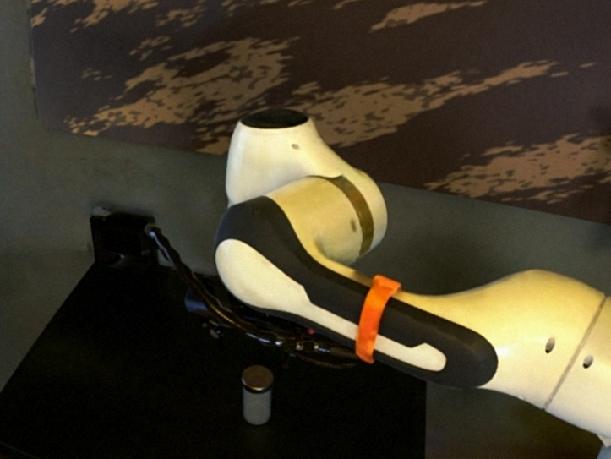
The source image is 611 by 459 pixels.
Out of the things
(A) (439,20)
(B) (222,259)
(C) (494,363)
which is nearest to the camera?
(C) (494,363)

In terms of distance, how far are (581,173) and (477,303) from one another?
493 millimetres

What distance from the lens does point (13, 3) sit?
0.839m

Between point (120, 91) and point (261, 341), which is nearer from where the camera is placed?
point (261, 341)

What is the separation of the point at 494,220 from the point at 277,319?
497 mm

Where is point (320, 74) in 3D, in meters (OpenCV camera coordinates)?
(0.018, -0.223, 0.765)

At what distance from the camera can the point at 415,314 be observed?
38.4cm

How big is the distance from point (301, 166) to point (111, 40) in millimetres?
487

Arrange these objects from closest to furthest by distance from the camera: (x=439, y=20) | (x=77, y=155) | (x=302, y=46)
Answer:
(x=439, y=20) → (x=302, y=46) → (x=77, y=155)

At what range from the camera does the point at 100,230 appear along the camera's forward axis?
992 mm

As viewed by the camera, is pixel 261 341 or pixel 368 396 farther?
pixel 368 396

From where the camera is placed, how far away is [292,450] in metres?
0.750

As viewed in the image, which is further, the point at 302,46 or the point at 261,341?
the point at 302,46

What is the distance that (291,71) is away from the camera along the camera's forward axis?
0.772 meters

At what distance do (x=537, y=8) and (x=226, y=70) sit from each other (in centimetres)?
45.5

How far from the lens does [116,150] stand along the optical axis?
0.957 metres

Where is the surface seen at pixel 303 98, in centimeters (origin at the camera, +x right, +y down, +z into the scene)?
(-0.5, -19.3, 79.1)

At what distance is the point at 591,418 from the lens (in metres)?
0.354

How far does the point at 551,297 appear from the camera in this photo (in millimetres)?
380

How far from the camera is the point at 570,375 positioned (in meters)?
0.355

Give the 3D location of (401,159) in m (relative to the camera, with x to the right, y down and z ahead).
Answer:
(0.145, -0.106, 0.810)

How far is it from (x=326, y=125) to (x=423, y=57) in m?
0.178
